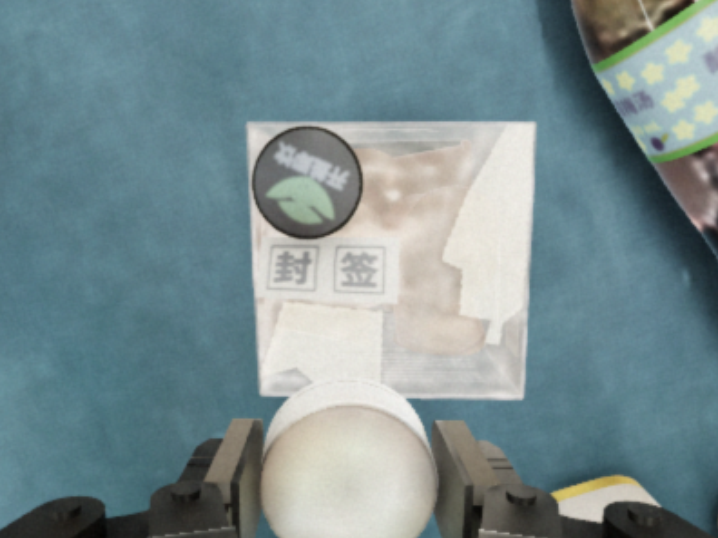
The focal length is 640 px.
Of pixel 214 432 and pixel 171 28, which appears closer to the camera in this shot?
pixel 171 28

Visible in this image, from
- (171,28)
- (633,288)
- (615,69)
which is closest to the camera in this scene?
(615,69)

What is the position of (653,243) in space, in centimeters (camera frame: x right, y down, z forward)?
(13.5, -1.1, 30.4)

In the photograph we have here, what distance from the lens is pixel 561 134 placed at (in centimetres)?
29.5

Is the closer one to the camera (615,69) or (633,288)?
(615,69)

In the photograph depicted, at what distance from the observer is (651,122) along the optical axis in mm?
253

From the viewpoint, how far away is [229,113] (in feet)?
0.955

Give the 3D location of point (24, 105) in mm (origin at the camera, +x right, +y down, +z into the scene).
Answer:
(-151, -73, 289)

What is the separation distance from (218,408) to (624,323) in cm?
20.0

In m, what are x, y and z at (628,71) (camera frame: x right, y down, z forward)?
(0.098, -0.072, 0.247)

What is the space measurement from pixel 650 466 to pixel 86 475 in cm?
28.6

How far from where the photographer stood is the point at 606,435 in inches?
12.51

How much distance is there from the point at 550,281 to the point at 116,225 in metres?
0.205

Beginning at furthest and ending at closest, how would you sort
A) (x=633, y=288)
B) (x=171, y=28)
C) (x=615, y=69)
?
(x=633, y=288) > (x=171, y=28) > (x=615, y=69)

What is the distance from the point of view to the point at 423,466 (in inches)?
5.46

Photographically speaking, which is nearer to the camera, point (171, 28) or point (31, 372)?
point (171, 28)

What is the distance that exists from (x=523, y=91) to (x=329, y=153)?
0.154 m

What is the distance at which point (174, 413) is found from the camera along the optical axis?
31.2 centimetres

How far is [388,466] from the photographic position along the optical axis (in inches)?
5.45

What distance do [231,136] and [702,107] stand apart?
0.614 feet

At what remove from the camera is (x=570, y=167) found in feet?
0.977

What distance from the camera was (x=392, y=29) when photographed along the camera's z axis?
28.7cm

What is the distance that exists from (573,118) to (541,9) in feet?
0.157
